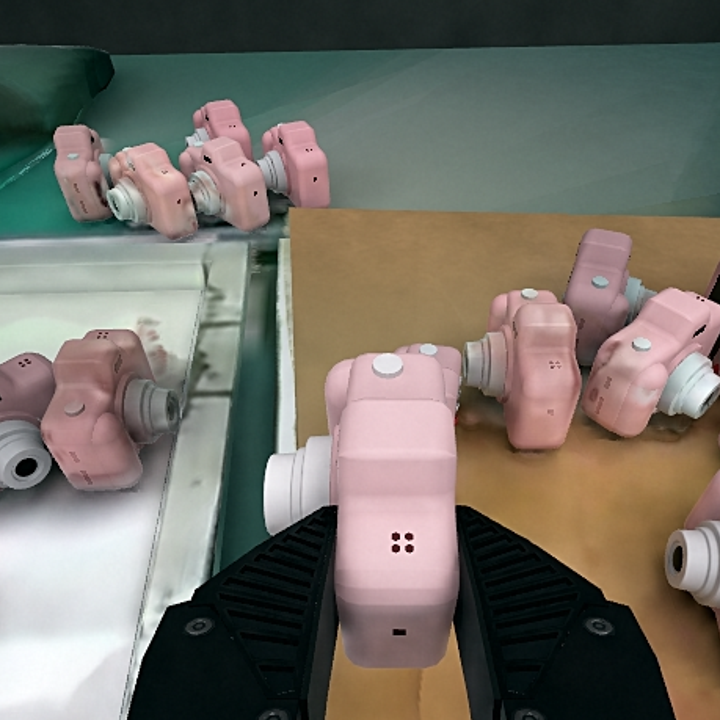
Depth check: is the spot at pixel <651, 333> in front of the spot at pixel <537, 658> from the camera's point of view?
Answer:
No
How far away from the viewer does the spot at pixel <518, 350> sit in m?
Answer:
Somewhere near 0.289 m.
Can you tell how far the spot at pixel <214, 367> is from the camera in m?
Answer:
It's about 0.357 m away.
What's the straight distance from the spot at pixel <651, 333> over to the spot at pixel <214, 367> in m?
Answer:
My estimate is 0.240 m.
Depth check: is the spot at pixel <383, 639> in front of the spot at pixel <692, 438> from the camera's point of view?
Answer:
Yes
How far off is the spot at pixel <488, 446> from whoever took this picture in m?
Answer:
Close to 0.309 m.
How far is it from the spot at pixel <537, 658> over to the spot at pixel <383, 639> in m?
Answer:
Around 0.049 m, point to point.
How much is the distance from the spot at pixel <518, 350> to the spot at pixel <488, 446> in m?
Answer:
Best guess: 0.055 m.
